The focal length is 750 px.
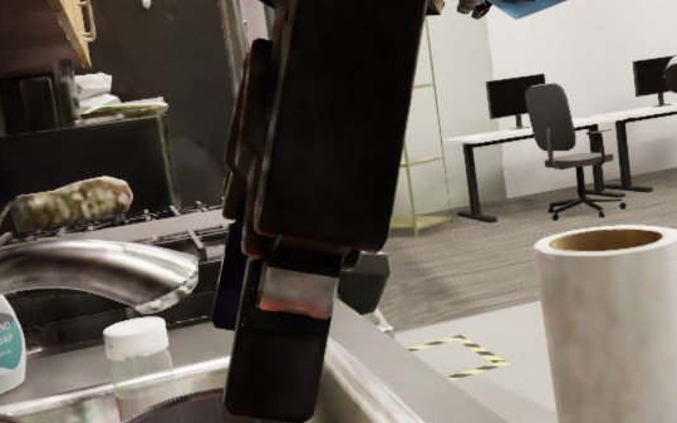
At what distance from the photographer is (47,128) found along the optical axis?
185.7 centimetres

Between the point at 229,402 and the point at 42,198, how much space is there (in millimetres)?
1549

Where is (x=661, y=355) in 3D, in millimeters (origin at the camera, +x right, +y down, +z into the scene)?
(114, 51, 266)

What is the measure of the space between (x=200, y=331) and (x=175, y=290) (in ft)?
1.735

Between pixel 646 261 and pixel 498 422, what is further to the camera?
pixel 498 422

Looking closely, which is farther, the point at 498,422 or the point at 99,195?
the point at 99,195

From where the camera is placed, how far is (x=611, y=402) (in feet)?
0.888

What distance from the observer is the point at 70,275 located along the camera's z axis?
0.496 metres

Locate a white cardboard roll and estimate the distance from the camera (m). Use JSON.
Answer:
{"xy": [594, 321], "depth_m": 0.268}

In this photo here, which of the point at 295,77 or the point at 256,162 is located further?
the point at 256,162

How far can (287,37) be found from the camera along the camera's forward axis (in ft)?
0.517

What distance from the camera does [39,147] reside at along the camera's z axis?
172.9 centimetres

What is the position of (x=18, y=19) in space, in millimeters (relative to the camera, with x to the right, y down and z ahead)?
(-572, -344, 1335)

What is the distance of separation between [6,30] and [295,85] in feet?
4.823

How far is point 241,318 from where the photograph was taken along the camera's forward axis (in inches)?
6.85

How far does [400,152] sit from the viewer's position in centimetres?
15.3

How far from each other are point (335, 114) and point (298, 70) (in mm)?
12

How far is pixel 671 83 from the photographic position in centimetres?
70.6
